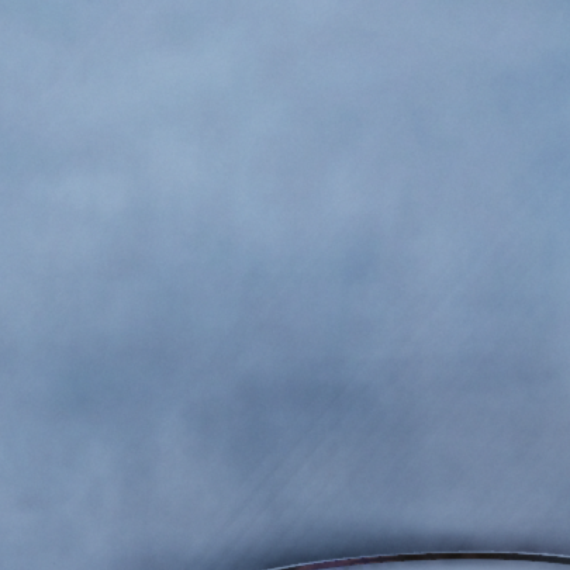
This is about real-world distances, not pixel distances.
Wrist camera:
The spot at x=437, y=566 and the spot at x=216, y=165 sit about 0.075 m from each other.
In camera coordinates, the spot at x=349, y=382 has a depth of 0.190 m.
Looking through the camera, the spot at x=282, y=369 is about 0.190 m away.
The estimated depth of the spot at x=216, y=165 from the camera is 0.185 m.
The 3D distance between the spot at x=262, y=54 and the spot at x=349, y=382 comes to 0.055 m.
